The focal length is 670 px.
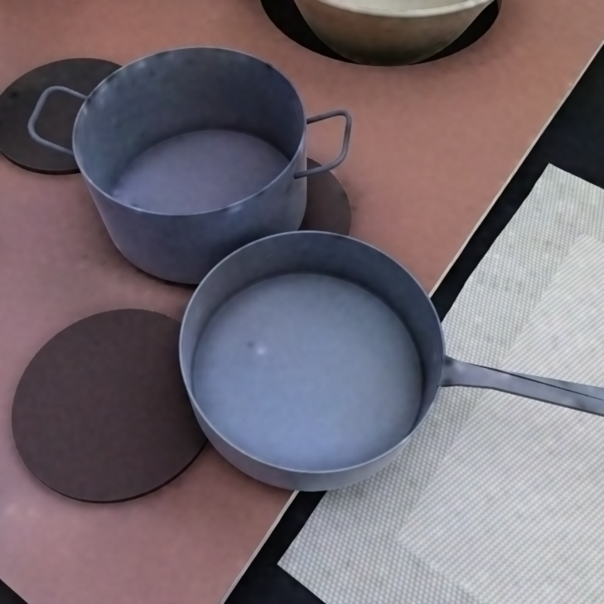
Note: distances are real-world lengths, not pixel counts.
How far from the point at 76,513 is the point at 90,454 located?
0.026 meters

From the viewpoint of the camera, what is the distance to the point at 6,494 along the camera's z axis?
30.1 cm

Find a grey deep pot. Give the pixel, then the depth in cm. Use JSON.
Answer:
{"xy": [159, 147], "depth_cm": 40.0}

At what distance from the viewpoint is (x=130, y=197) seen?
381 mm

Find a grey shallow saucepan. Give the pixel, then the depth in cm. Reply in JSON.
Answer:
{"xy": [351, 378], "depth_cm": 32.6}

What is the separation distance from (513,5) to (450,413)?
0.300 meters

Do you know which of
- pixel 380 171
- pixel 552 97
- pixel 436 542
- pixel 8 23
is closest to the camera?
pixel 436 542

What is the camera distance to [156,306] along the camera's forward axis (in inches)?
13.81

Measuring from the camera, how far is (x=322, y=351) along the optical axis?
0.332 metres

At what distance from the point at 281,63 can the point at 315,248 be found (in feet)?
0.571

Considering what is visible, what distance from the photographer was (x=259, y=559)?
1.070 ft

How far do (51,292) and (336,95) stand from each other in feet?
0.699

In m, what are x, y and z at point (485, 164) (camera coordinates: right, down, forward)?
(0.109, -0.081, 0.400)

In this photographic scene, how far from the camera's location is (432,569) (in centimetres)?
32.2

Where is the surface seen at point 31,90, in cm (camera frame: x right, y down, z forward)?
(-17.2, -13.4, 42.8)

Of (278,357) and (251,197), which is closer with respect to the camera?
(251,197)

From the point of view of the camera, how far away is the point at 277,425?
31.2 centimetres

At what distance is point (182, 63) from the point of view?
0.365 metres

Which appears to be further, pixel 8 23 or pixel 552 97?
pixel 8 23
